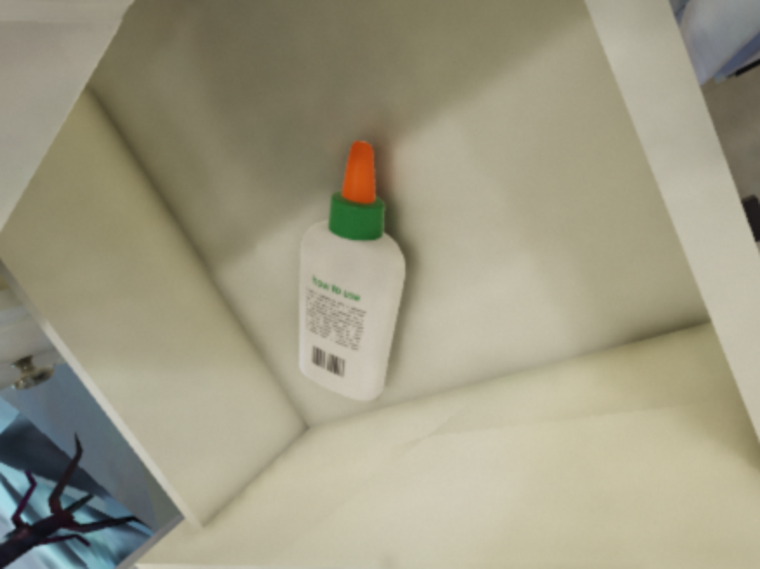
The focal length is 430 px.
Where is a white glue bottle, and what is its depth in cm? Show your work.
Location: (366, 298)
Endpoints: (299, 302), (396, 320)
Apparent size = √((396 - 299)² + (320 - 302)²) = 99 px
True size ≈ 5.7 cm
Depth = focal length · true size / apparent size = 430 · 5.7 / 99 = 24.8 cm
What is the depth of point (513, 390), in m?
0.221
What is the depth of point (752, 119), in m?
0.720
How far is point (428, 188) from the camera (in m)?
0.215
